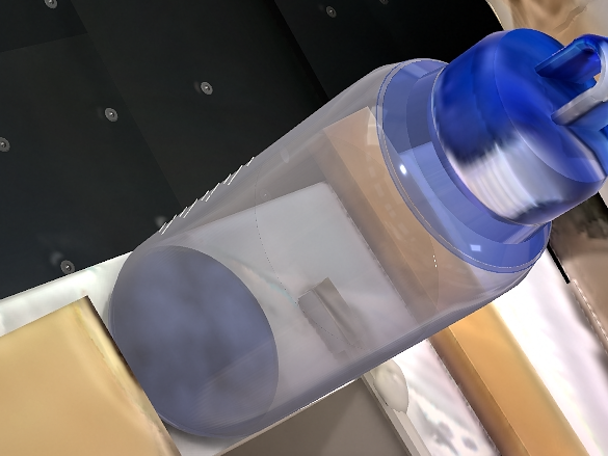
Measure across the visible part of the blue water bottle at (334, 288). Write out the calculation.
Real size ≈ 9.8 cm
Edge pixels: (251, 160), (383, 362)
Size in the image = √((383 − 251)² + (362 − 160)²) = 241 px
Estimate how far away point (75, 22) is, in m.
0.97
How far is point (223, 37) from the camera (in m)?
1.05
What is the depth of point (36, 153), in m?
0.91
